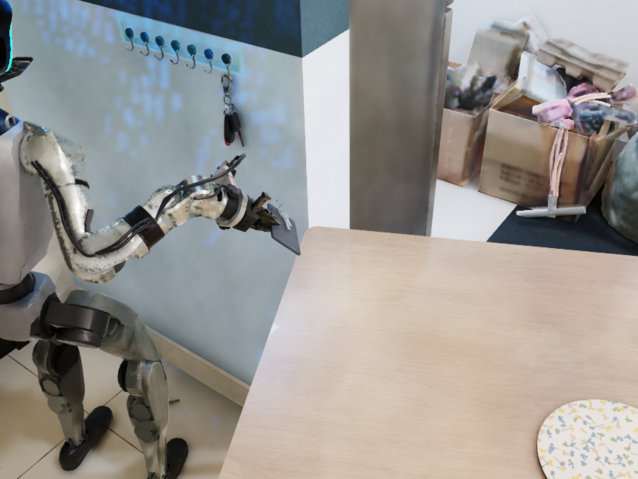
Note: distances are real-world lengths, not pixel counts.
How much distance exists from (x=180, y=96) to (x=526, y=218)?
65.06 inches

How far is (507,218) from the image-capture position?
8.515 feet

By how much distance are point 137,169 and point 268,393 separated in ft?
2.676

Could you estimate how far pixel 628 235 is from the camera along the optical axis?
8.075 feet

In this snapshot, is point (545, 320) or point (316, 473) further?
point (545, 320)

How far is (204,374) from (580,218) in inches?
61.47

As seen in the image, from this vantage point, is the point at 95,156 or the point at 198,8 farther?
the point at 95,156

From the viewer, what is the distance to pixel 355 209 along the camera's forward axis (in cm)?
160.2

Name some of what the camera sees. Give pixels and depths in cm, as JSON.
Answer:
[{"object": "badge holder", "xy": [291, 239], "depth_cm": 118.5}]

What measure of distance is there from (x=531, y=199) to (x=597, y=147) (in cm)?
31.6

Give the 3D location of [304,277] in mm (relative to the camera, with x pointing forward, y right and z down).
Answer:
(1198, -27, 70)

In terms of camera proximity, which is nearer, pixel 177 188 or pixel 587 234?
pixel 177 188

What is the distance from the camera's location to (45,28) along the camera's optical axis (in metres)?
1.524

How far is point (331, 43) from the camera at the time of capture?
1180 mm

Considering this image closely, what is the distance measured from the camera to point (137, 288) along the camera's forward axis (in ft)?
6.387

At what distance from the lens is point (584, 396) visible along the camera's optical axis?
97.2 centimetres

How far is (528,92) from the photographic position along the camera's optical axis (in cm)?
272.0

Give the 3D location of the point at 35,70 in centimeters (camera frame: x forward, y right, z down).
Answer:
(164.6, -70.3, -41.9)
